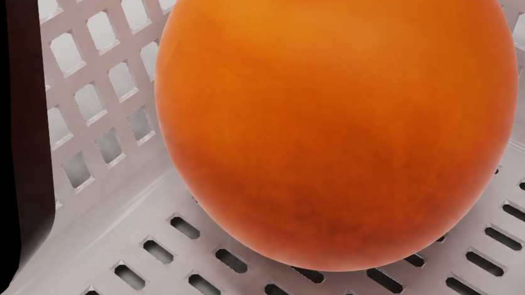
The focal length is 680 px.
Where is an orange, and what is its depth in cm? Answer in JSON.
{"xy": [389, 145], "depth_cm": 11.7}
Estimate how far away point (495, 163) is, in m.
0.135
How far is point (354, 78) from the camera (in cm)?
11.4
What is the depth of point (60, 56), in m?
0.232
